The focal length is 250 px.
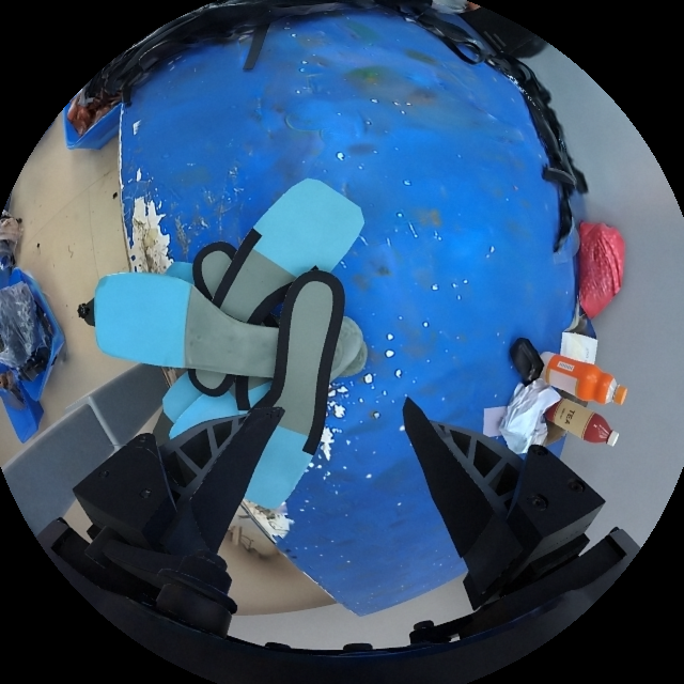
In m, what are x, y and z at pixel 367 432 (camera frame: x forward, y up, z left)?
(0.344, -0.130, -0.036)

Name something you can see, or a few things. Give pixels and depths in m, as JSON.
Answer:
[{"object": "crumpled bag", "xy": [593, 293], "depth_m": 0.361}, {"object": "blue container", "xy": [58, 339], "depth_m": 0.617}, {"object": "crumpled white sheet", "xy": [519, 412], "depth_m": 0.387}, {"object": "black strips", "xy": [569, 172], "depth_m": 0.306}, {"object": "insole", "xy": [309, 235], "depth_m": 0.201}, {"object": "orange bottle", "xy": [583, 388], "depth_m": 0.288}]

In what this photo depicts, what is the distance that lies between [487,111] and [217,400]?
660 mm

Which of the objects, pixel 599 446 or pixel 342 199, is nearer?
pixel 342 199

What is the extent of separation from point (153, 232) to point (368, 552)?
2.294 feet

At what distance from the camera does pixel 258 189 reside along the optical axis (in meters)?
0.247

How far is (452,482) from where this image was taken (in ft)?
0.214

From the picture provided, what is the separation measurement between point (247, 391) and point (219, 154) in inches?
11.44

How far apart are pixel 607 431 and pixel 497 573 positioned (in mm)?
591

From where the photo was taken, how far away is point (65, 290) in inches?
25.44

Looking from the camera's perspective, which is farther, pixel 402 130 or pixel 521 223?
pixel 521 223

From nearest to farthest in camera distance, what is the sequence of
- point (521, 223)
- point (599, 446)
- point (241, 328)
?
point (241, 328), point (521, 223), point (599, 446)

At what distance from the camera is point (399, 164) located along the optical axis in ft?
0.900

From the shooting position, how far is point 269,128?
0.752 feet

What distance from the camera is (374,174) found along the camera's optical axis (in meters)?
0.272

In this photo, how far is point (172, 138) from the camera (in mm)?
199

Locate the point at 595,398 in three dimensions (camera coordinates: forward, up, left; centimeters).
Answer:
(26.6, -9.7, -43.9)

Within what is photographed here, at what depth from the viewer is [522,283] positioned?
0.359 meters
